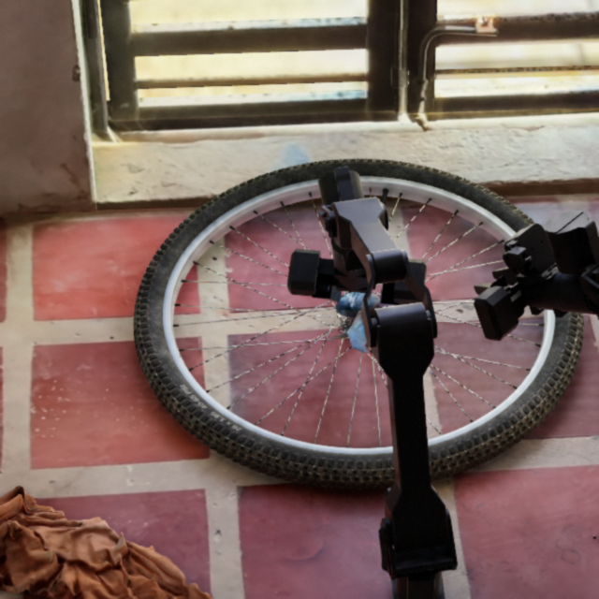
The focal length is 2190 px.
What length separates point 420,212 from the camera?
3.388 metres

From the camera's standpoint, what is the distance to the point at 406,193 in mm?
3346

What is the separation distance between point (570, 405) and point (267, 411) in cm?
42.5

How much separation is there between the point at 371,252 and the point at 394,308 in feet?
0.286

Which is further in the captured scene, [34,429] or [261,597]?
[34,429]

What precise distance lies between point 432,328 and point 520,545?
0.402m

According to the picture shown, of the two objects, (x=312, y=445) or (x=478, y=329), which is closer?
(x=312, y=445)

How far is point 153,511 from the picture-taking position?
293.7 cm

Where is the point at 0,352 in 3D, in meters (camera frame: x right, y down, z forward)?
(-0.431, 0.076, 3.165)

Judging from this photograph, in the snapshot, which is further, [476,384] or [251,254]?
[251,254]

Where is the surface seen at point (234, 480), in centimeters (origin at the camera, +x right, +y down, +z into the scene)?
(-8.8, 24.6, 297.7)

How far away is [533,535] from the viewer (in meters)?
2.896

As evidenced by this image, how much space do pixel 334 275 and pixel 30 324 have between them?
0.513 meters

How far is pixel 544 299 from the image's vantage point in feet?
9.200

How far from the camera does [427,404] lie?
3.080m

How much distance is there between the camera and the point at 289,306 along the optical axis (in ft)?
10.515

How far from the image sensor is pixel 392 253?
2.681 m
